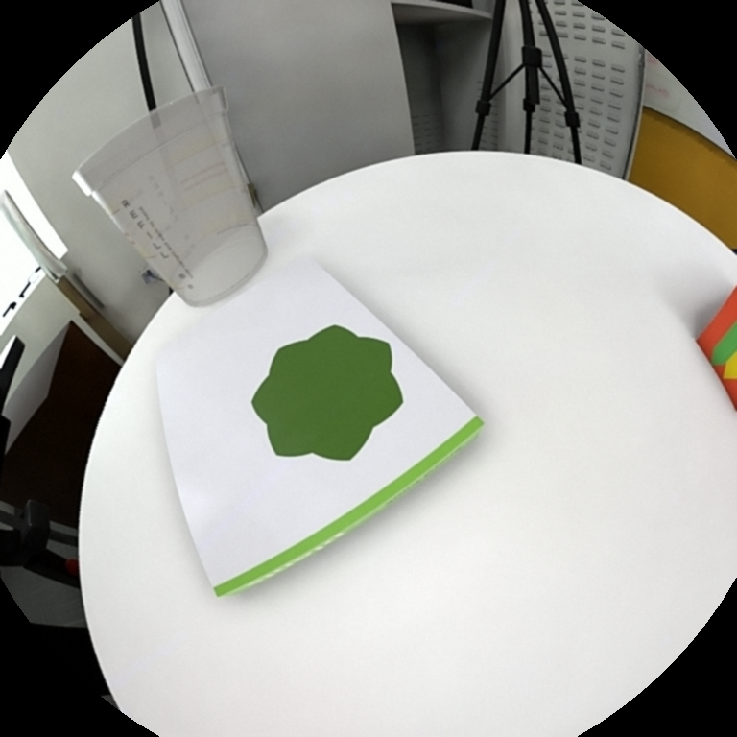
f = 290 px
<question>The small book near (368, 418) and the clear measuring cup near (193, 227): which of them is farther from the lens?</question>
<answer>Ranking the small book near (368, 418) and the clear measuring cup near (193, 227) by depth, the farther comes out as the clear measuring cup.</answer>
<question>does point (56, 438) sit closer to the lens than point (478, 512) does
Return a boolean.</question>
<answer>false</answer>
<question>How far is point (147, 551) from me, looking through this camera?</question>
<answer>The z-distance from the camera to point (147, 551) is 0.08 m.</answer>
<question>farther from camera: point (113, 457) or point (407, 486)?</question>
<answer>Seen from the camera, of point (113, 457) and point (407, 486) the further one is point (113, 457).</answer>
